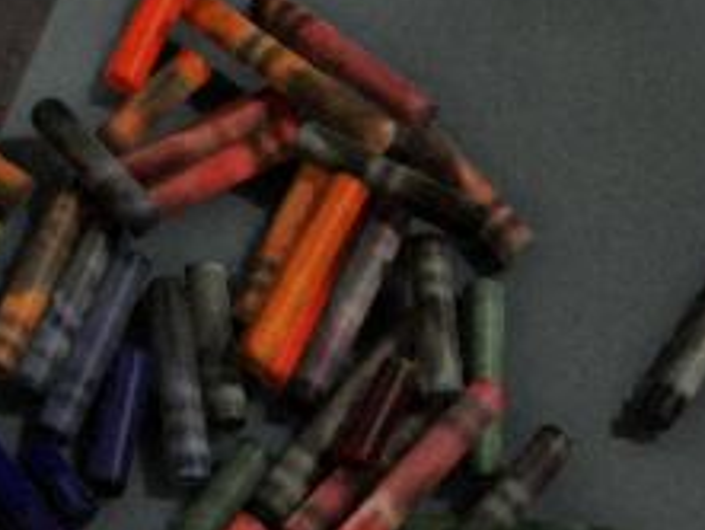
Q1. How far back from the lens is the dark red crayon at (x=362, y=445)?
A: 0.833 meters
B: 0.403 meters
A1. B

Q2. How far away does the surface at (x=132, y=135) sit from the point where this was shot?
A: 1.381 meters
B: 2.444 meters
C: 0.780 meters
D: 0.441 meters
A2. D

Q3. Work out how far the surface at (x=74, y=269) is from the camera's viewpoint.
A: 0.918 meters
B: 0.426 meters
A3. B

Q4. From this vantage point, how far off is the orange crayon at (x=275, y=311)?
A: 0.415 meters
B: 0.230 meters
A4. A

Q5. How far into the scene is the surface at (x=126, y=423), counting from the camera?
A: 0.627 meters
B: 0.413 meters
C: 0.952 meters
D: 0.272 meters
A5. B

Q6. Work out how far the surface at (x=543, y=279) is from the camera's viewpoint.
A: 0.119 meters
B: 0.184 meters
C: 0.436 meters
D: 0.283 meters
A6. C

Q7. How far does the surface at (x=665, y=381) lie from the point of view of this shot?
A: 0.418 meters
B: 0.123 meters
C: 0.227 meters
A7. A

